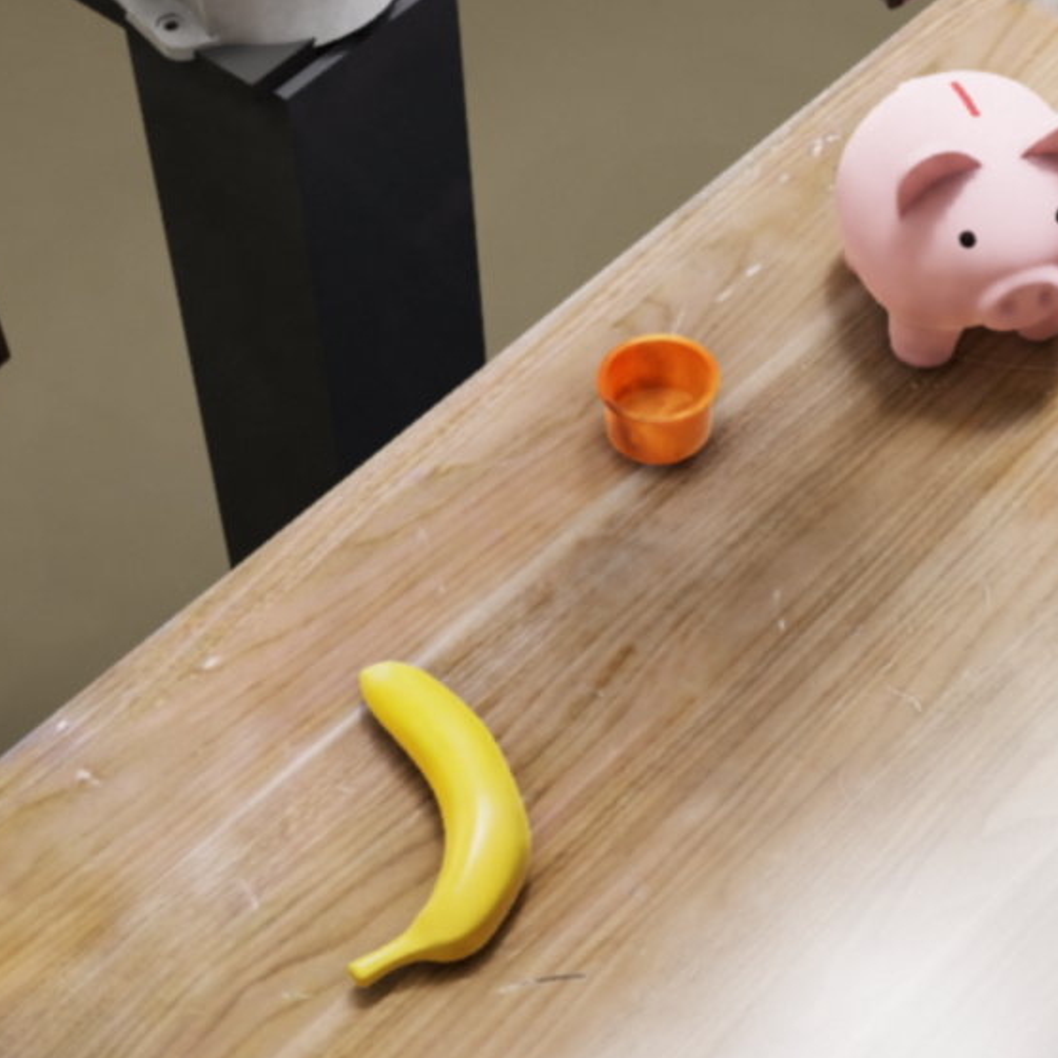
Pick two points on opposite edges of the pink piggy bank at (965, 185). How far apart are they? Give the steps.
Actual size ≈ 14.3 cm
Opposite edges: (941, 363), (981, 72)
Size in the image = √((981 − 941)² + (363 − 72)²) = 294 px
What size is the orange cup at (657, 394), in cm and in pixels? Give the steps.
Actual size ≈ 6.5 cm
Opposite edges: (657, 333), (657, 463)
Size in the image = 463 − 333 = 130 px
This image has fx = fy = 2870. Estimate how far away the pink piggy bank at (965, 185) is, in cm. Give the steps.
Depth = focal length × actual size / size in the image = 2870 × 14.3 / 294 = 139.6 cm
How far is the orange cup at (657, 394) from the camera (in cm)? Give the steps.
Depth = focal length × actual size / size in the image = 2870 × 6.5 / 130 = 143.5 cm
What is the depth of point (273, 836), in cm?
130.9
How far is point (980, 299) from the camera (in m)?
1.372
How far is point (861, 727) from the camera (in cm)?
130.9
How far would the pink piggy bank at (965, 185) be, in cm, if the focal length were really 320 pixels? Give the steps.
Depth = focal length × actual size / size in the image = 320 × 14.3 / 294 = 15.6 cm
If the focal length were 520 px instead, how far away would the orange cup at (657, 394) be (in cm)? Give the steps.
Depth = focal length × actual size / size in the image = 520 × 6.5 / 130 = 26.0 cm
